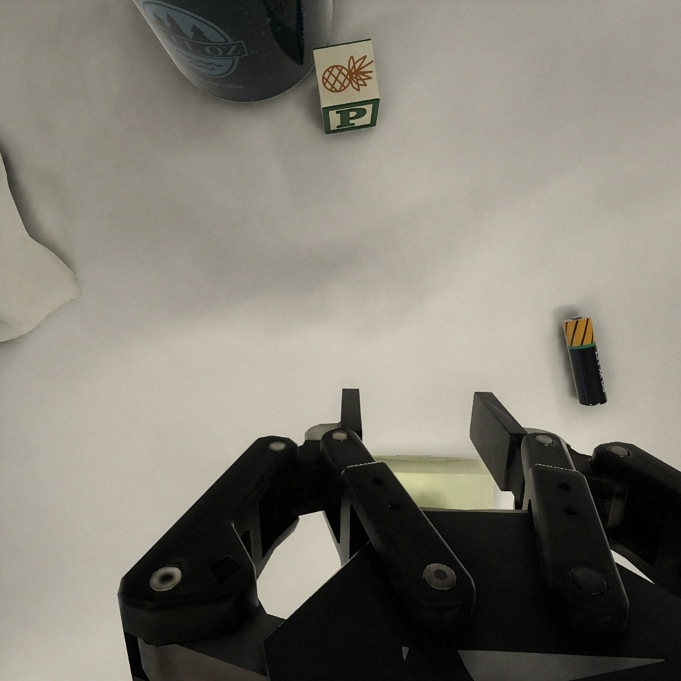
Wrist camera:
Query: Is the wooden block near <345, 87> nearer to the point the photo was taken from than pixel <39, 53>? Yes or no?
Result: yes
Query: Please report the distance between the lens and pixel <276, 502>. Report lengths in cm. Leave out the unit.
Result: 11
Query: What distance is pixel <399, 10> from the camera at? Report lengths in cm. Leave out the unit.
Result: 23
Query: Work out how far the aa battery near <586, 384> is from the camera's viewpoint. Report lengths in cm. Leave out the unit.
Result: 23
Query: Which one's nearer, pixel <166, 556> or pixel <169, 320>?
Result: pixel <166, 556>
